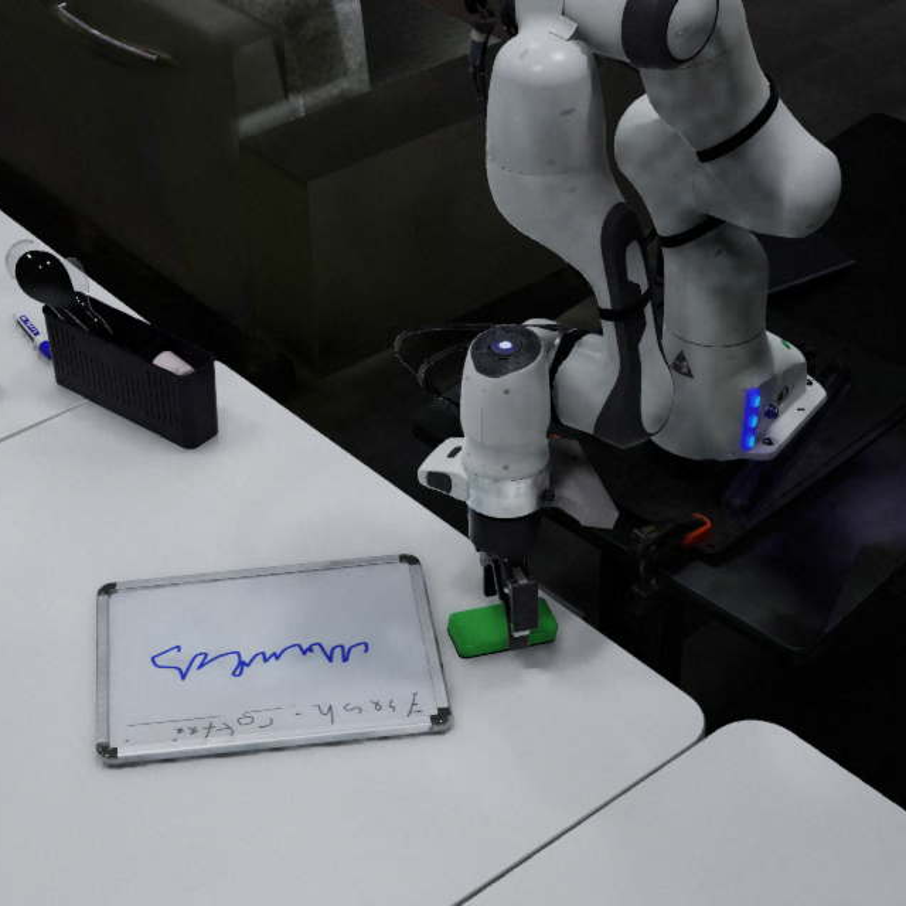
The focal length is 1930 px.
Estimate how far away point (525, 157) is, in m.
1.739
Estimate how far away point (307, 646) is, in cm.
204.0
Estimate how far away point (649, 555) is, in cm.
204.7
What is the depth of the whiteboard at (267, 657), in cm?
202.0
